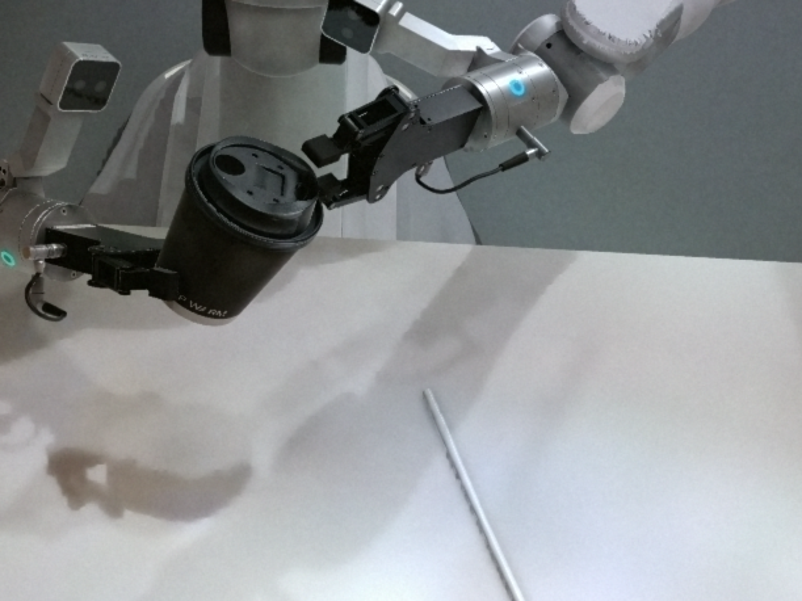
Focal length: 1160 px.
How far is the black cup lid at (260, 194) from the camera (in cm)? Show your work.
Physical size: about 8.9 cm
Endpoints: (191, 160), (321, 225)
Apparent size = sqrt((321 - 191)^2 + (225 - 160)^2) = 145 px
Depth = focal length * physical size / apparent size = 1160 * 8.9 / 145 = 71.2 cm
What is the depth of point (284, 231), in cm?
71.1
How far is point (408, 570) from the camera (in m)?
0.92
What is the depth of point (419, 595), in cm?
90.7
